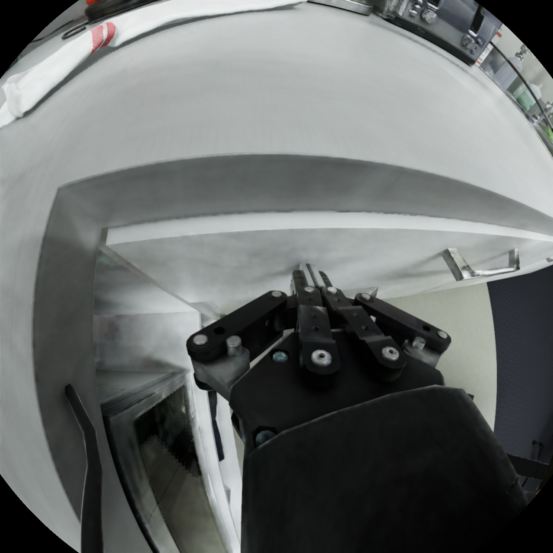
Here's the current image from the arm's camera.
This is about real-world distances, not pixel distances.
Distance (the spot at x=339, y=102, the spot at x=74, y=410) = 16.3 centimetres
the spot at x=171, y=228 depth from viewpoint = 10.1 centimetres
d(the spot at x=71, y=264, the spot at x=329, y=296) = 12.4 centimetres
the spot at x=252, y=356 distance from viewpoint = 10.8 centimetres
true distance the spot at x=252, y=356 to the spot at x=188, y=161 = 8.8 centimetres
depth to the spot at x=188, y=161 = 6.7 centimetres
